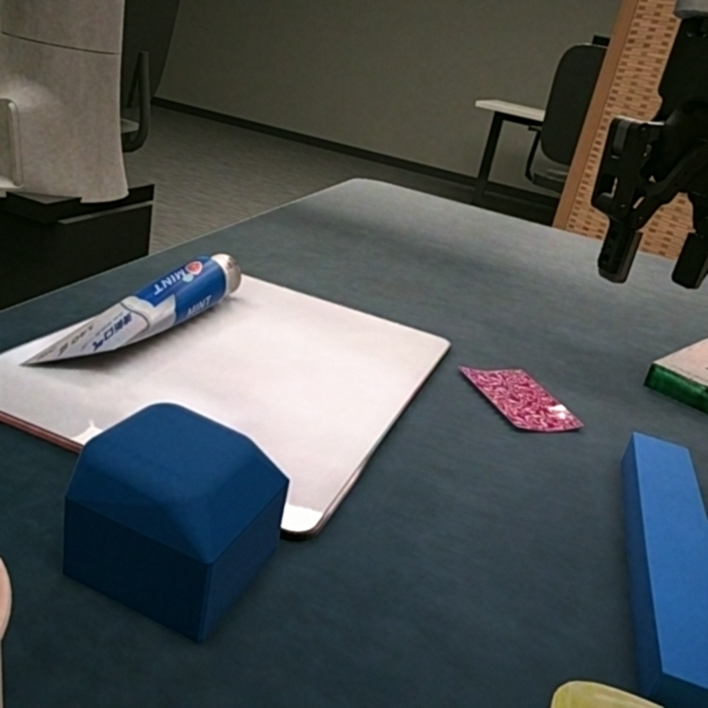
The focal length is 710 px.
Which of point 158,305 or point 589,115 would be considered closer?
point 158,305

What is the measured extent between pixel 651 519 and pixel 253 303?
0.333 m

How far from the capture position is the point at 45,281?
0.711 m

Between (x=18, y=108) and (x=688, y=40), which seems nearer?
(x=688, y=40)

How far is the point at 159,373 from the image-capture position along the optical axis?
1.410 feet

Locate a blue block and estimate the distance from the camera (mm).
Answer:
[189,519], 245 mm

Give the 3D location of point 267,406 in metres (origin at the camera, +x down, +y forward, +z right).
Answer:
(0.031, 0.419, -0.051)

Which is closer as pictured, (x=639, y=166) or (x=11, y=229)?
(x=639, y=166)

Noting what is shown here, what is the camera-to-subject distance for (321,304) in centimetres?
59.3

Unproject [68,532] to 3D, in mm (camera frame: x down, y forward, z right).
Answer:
(67, 268, -107)

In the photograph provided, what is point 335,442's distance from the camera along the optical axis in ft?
1.304

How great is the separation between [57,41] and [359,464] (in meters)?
0.514

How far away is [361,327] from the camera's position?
56.3cm

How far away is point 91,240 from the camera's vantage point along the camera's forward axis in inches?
28.48

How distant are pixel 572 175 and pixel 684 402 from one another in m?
1.072

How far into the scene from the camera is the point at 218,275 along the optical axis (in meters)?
0.522

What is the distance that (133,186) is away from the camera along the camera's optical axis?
782 millimetres

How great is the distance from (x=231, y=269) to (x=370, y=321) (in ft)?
0.391

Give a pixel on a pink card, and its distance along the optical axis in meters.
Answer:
[516, 400], 0.505 meters
